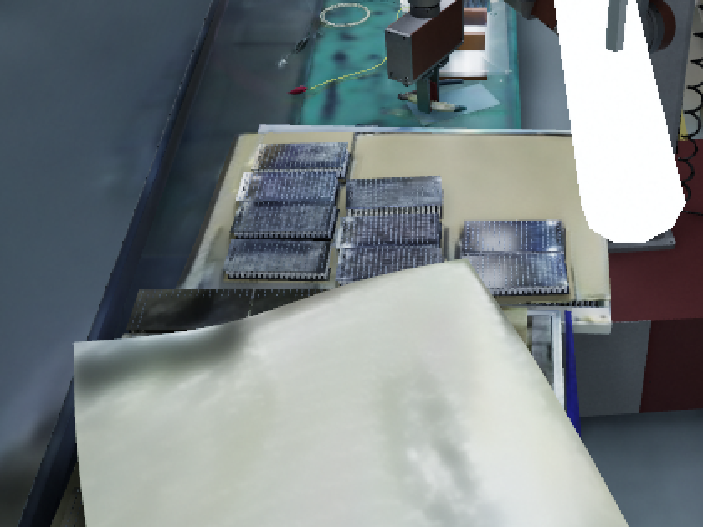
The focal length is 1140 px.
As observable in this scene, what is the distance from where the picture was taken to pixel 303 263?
1.513 metres

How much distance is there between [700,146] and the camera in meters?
2.474

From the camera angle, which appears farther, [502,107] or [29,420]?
[502,107]

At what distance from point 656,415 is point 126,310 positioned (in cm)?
120.2

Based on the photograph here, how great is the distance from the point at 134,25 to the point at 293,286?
31.66 inches

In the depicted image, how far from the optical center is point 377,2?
2161 millimetres

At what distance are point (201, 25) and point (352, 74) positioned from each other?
0.310 meters

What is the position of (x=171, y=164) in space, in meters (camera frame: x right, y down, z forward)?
(-0.277, -0.153, 1.815)

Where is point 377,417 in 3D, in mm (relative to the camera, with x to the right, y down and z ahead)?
(27, 158, 1166)

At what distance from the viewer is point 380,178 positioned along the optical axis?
163.7 centimetres

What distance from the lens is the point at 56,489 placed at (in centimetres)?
132.3

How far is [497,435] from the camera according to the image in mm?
1136

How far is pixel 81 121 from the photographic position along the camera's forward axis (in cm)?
186.5

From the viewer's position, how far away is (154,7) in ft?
7.035

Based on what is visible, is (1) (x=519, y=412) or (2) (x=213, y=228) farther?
(2) (x=213, y=228)

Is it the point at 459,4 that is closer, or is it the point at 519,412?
the point at 519,412

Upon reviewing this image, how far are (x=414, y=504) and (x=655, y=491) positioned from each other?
121.0 centimetres
